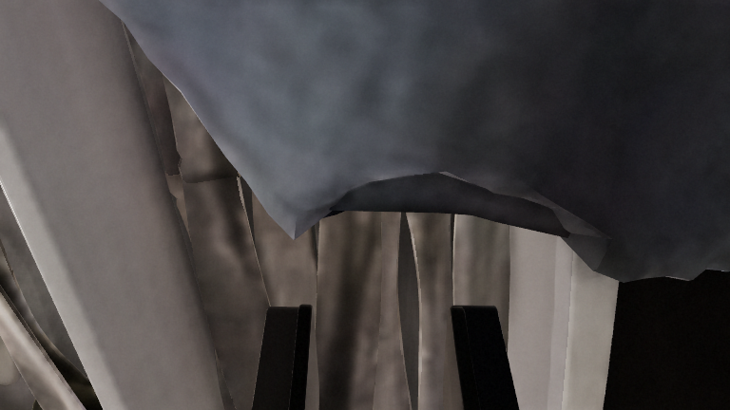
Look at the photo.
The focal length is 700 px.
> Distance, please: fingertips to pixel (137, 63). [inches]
Looks like 3.0 inches.
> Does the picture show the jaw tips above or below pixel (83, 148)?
In the picture, the jaw tips are below pixel (83, 148).
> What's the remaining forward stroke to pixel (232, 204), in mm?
Approx. 49 millimetres.
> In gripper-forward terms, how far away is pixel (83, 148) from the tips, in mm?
About 32 millimetres, forward only.
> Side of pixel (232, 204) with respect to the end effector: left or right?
I'm going with left.
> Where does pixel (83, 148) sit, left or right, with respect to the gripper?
Looks like left.
